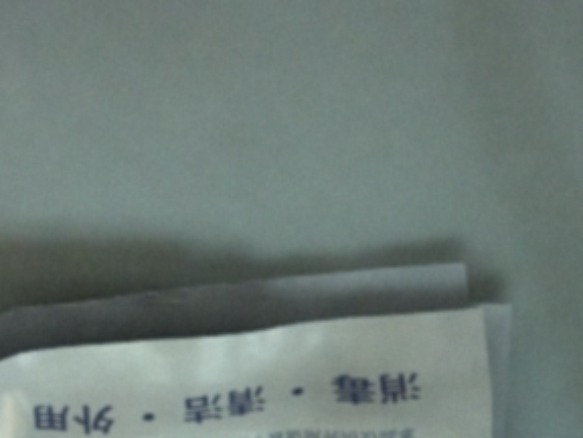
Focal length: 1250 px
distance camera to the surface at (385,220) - 118mm
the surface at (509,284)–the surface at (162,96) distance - 38mm
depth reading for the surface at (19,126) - 114mm
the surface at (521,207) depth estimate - 118mm
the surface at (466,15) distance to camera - 111mm
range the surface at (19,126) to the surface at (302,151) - 26mm
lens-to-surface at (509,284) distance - 121mm
